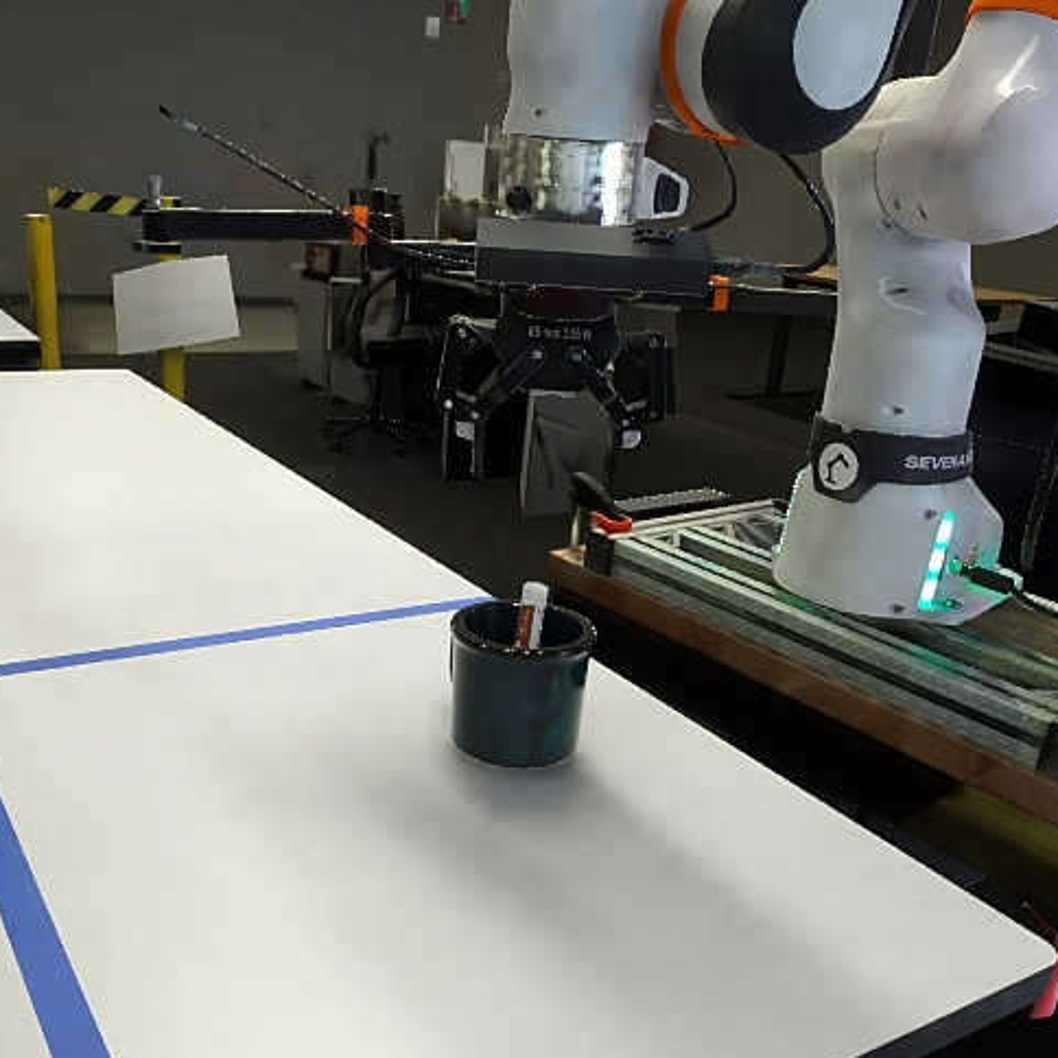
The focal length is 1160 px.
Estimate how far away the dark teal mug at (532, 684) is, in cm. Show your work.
Physical size ≈ 9.6 cm
Endpoints: (450, 680), (585, 688)
Size in the image = sqrt((585 - 450)^2 + (688 - 680)^2) = 135 px
Depth = focal length * physical size / size in the image = 1160 * 9.6 / 135 = 82.5 cm
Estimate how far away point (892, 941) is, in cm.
66.3
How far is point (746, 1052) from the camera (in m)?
0.570
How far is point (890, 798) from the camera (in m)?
0.905
